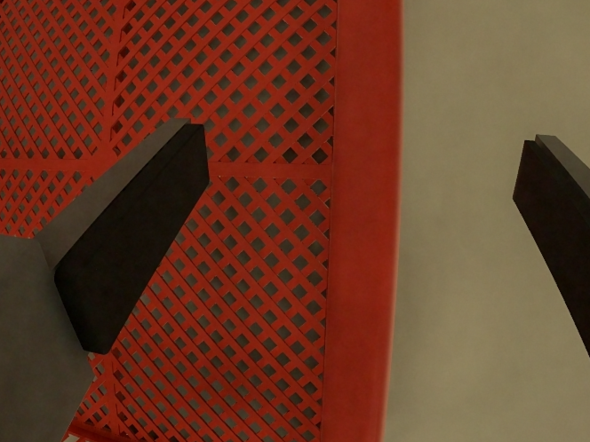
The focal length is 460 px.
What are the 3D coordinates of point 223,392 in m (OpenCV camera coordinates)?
(-0.033, 0.078, 0.195)

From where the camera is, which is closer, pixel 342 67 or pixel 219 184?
pixel 342 67

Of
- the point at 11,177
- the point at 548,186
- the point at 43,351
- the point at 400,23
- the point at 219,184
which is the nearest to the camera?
the point at 43,351

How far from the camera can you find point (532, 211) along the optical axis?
6.9 centimetres

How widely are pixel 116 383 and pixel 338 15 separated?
0.201m

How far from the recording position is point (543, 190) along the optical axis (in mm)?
64

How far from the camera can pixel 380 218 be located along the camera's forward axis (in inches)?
3.34

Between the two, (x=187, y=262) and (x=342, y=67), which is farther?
(x=187, y=262)

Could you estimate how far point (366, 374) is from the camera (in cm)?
8.7

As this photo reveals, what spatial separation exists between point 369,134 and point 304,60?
0.105 metres

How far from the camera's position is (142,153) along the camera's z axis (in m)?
0.068

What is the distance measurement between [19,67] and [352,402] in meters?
0.243

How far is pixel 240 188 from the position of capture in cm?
18.6

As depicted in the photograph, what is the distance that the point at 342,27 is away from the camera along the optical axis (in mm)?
84

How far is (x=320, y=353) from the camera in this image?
18.2 centimetres

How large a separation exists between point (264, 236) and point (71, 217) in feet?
0.436

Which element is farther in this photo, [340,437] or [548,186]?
[340,437]

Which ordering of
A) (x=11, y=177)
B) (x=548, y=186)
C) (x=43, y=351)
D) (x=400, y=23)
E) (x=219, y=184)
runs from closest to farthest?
(x=43, y=351) → (x=548, y=186) → (x=400, y=23) → (x=219, y=184) → (x=11, y=177)

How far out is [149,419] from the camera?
20.6 cm

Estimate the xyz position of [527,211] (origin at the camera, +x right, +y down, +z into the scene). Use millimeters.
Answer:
(40, -1, 71)

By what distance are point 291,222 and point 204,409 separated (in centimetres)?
9.7

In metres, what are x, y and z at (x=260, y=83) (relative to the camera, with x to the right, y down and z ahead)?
(-0.014, -0.056, 0.180)
